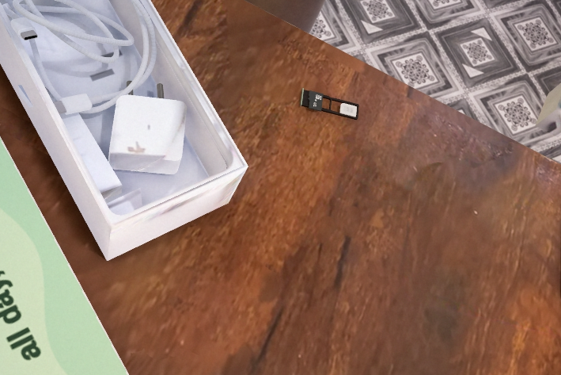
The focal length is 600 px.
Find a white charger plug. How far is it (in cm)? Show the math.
Position in the image: (156, 129)
Edge pixels: (143, 172), (151, 97)
Apparent size = sqrt((151 - 143)^2 + (172 - 97)^2) = 75 px
Physical size ≈ 4.6 cm
Depth = focal length * physical size / apparent size = 600 * 4.6 / 75 = 36.8 cm
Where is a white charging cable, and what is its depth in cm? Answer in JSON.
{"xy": [76, 103], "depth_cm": 36.1}
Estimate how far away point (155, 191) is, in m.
0.379
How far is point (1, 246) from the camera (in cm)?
30.5
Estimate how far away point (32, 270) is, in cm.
30.4
